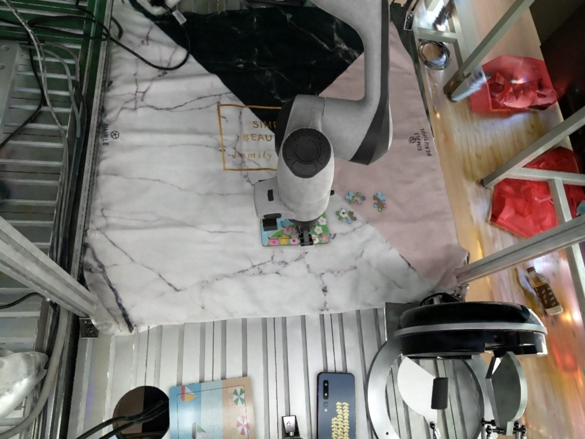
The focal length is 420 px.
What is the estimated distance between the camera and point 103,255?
829 millimetres

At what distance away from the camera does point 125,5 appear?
103.7 centimetres

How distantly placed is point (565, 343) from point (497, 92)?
1267 millimetres

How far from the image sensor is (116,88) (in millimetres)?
960

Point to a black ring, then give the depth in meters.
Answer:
(466, 328), 0.670 meters

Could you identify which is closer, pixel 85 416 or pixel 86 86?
pixel 85 416

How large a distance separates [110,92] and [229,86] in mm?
269

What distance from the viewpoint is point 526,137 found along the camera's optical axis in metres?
2.21

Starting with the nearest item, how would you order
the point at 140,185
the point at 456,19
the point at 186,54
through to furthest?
1. the point at 140,185
2. the point at 186,54
3. the point at 456,19

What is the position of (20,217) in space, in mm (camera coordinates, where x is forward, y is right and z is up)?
(754, -482, 4)

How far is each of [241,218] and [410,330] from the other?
0.41m

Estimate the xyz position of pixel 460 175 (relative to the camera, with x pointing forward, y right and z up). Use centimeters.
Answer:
(203.0, 80.4, 21.2)

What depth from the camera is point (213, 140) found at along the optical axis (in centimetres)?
96.9

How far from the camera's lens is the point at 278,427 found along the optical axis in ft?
2.58

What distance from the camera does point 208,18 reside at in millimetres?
1093

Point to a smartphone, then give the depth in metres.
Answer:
(331, 386), 0.820 metres

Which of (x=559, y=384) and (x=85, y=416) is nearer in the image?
(x=85, y=416)

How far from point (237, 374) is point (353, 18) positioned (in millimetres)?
641

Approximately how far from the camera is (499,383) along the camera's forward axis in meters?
0.68
